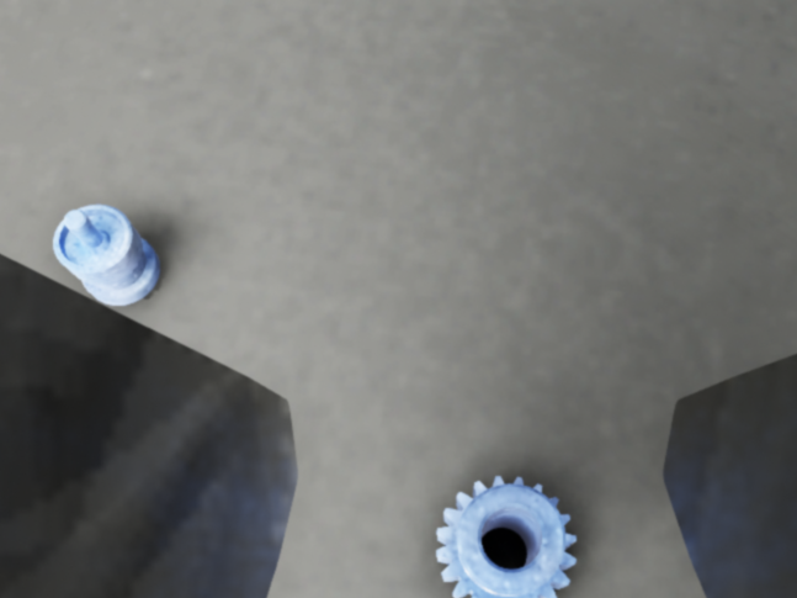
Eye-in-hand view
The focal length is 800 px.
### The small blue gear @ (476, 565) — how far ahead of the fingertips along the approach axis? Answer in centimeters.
Approx. 0.6 centimeters

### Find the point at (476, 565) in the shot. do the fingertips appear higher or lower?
Higher

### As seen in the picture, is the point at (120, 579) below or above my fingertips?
Below

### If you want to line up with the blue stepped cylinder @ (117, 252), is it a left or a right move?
Left

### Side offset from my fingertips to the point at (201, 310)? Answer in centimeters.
5.1 centimeters to the left

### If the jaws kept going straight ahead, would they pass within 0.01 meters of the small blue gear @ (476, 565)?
No

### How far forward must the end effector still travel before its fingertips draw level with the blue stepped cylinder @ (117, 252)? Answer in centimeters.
Approx. 5.3 centimeters

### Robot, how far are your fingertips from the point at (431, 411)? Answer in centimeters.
Approx. 5.0 centimeters

